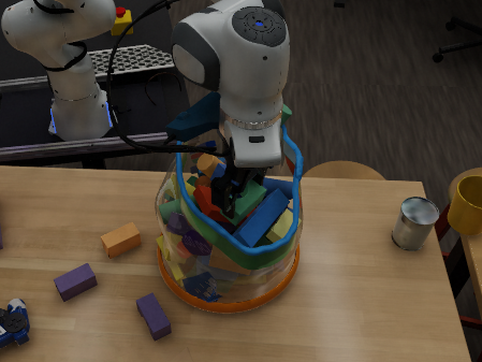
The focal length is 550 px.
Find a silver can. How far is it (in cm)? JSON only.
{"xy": [409, 237], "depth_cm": 112.2}
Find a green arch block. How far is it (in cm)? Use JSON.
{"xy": [248, 202], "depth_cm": 91.5}
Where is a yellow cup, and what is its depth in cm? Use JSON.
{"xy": [473, 210], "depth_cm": 110.3}
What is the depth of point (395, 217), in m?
1.212
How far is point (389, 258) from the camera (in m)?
1.142
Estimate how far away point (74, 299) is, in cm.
110.8
